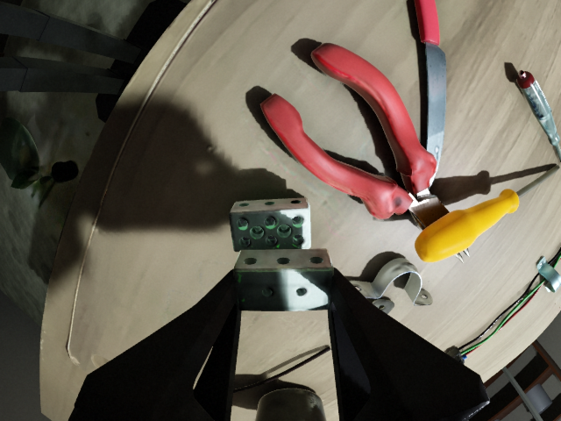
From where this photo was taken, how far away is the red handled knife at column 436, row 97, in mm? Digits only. 123
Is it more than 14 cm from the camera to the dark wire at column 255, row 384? yes
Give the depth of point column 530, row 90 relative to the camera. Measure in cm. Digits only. 10.6
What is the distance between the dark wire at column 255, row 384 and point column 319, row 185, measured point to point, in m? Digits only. 0.187
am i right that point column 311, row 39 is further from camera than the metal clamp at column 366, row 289 no
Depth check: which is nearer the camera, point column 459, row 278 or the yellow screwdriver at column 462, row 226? yellow screwdriver at column 462, row 226
